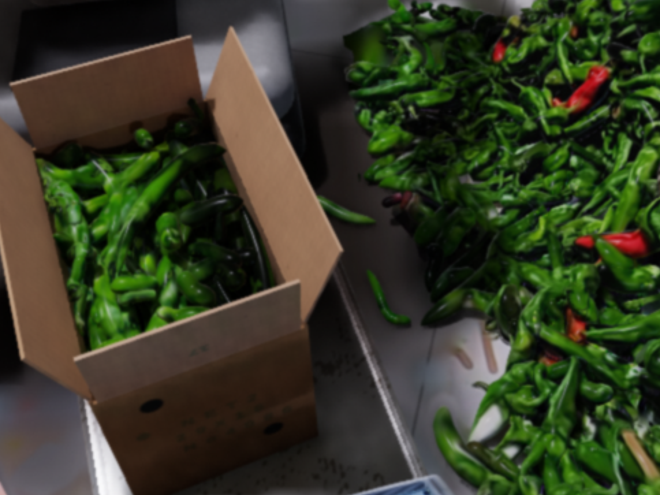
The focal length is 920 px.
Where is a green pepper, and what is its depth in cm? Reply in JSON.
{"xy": [463, 468], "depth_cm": 96.3}
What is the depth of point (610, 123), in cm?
124.2
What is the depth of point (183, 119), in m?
0.915
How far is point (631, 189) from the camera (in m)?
1.102
